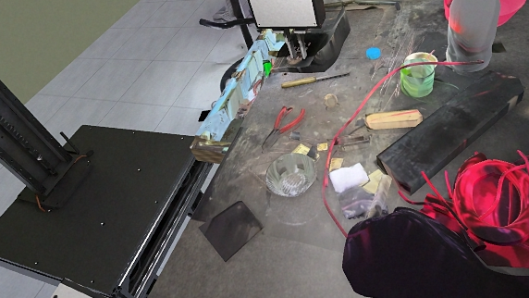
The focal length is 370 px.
Measured across, the long black block at (444, 136) comes to 8 cm.
The fluted bowl at (300, 173) appears at a camera distance of 65 cm.
The real width of the fluted bowl at (300, 173) is roughly 9 cm.
Comparing how far the red handled pliers at (272, 135) and the long black block at (444, 136) are from the camera, the farther is the red handled pliers.
